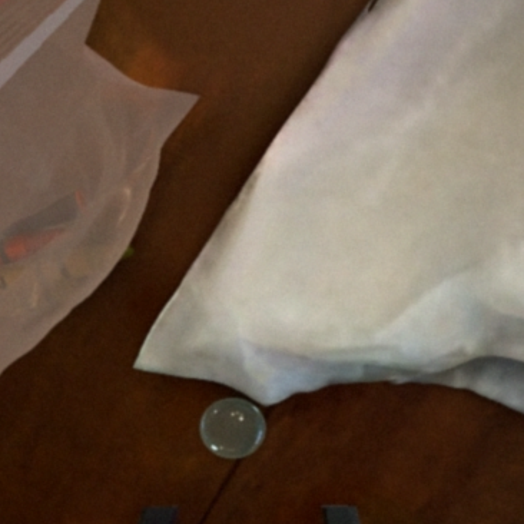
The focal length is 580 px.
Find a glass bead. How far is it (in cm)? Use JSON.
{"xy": [248, 427], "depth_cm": 17.6}
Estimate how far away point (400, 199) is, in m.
0.134
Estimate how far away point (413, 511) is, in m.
0.194
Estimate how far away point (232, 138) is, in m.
0.158
